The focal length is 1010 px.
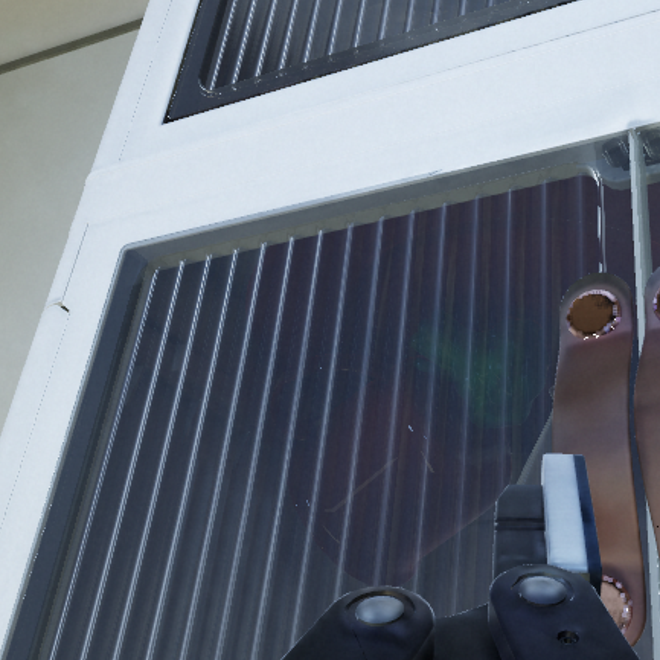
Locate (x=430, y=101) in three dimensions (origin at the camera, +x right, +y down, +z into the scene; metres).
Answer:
(0.035, -0.079, 0.339)

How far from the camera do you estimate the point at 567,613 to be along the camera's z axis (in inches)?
4.38

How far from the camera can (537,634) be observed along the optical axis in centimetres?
10.8

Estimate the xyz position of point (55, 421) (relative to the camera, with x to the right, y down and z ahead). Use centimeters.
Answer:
(-8.9, 2.9, 36.0)

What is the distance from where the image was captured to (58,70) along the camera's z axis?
4.493 feet

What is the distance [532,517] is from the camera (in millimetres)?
143

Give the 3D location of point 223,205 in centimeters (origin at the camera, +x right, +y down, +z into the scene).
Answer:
(-3.7, -4.6, 37.0)

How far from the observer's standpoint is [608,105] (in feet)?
0.972

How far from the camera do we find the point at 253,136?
380 mm

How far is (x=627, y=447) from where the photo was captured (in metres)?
0.229

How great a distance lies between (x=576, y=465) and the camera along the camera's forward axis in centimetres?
15.1

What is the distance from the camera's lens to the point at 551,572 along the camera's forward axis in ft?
0.391
